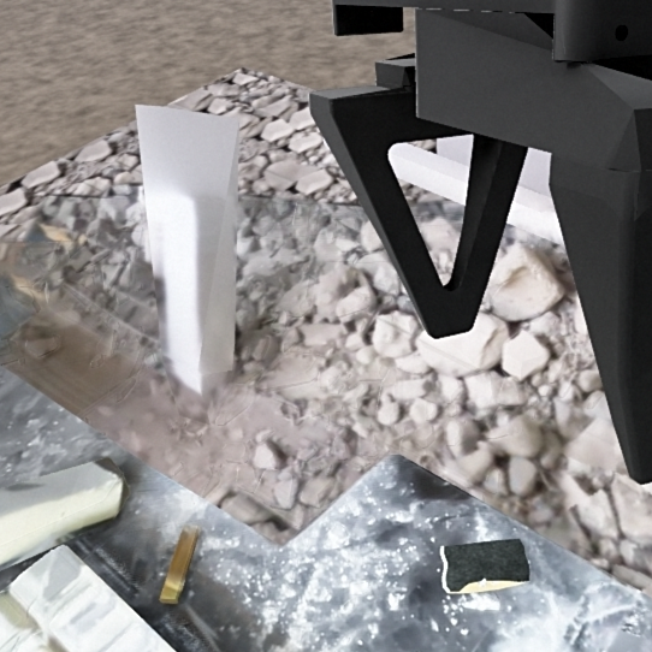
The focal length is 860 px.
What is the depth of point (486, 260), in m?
0.260
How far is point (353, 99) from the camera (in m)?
0.226
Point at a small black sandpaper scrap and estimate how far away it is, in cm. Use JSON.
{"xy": [462, 572], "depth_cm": 42.6}
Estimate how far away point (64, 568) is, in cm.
41.0
